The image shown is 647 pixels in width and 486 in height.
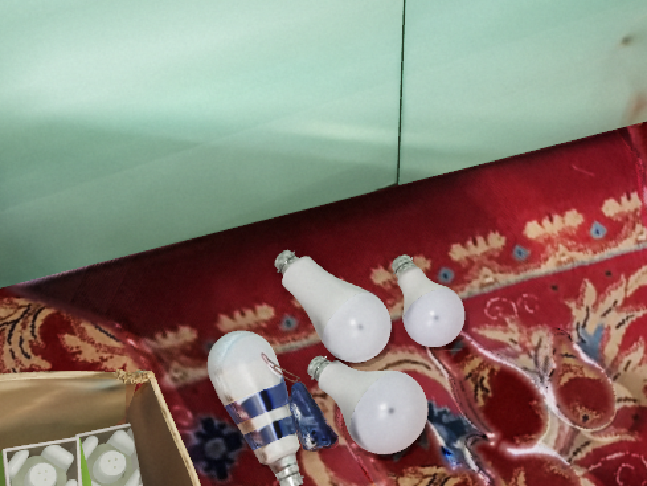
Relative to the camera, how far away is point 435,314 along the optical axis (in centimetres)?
352.6

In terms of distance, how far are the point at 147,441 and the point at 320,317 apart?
0.822 ft

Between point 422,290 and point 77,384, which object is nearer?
point 77,384

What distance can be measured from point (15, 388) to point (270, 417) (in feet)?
0.96

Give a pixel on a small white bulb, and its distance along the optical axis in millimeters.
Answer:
(422, 305), 3530 millimeters

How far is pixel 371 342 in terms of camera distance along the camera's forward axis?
11.552 feet

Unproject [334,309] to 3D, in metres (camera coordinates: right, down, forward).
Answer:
(0.010, 0.063, 3.523)

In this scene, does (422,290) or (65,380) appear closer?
(65,380)

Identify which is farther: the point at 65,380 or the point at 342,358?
the point at 342,358

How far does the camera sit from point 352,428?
11.454 ft

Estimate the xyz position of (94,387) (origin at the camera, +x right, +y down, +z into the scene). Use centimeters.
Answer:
(-20.8, 13.1, 333.6)

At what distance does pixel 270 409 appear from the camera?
11.490 ft

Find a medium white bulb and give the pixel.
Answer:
[347,335]

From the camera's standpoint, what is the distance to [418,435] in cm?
350.5

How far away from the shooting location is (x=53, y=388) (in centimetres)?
333.1

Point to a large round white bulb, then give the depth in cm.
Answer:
[396,424], 347.5 cm

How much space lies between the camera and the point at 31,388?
332.4 cm

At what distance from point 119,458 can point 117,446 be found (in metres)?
0.02

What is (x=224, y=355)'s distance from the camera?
138.19 inches

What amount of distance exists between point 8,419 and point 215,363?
0.23m
